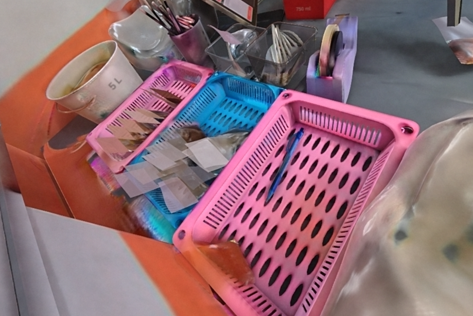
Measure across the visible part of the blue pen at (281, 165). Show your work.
Real size ≈ 12.6 cm
Endpoints: (267, 196), (298, 130)
Size in the image = √((298 − 267)² + (196 − 130)²) = 73 px
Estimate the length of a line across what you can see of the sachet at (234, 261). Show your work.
Real size ≈ 6.9 cm
Endpoints: (215, 243), (254, 280)
Size in the image = √((254 − 215)² + (280 − 243)²) = 54 px
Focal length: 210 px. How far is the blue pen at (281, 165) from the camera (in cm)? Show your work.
Depth = focal length × real size ÷ size in the image = 210 × 12.6 ÷ 73 = 36.2 cm
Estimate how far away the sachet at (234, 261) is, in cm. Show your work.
Depth = focal length × real size ÷ size in the image = 210 × 6.9 ÷ 54 = 26.8 cm
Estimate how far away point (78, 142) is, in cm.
62.6
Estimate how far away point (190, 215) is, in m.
0.297
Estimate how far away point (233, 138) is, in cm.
38.6
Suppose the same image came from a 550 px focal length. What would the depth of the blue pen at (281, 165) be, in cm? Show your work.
Depth = focal length × real size ÷ size in the image = 550 × 12.6 ÷ 73 = 94.9 cm
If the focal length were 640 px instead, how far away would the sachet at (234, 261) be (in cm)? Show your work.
Depth = focal length × real size ÷ size in the image = 640 × 6.9 ÷ 54 = 81.8 cm
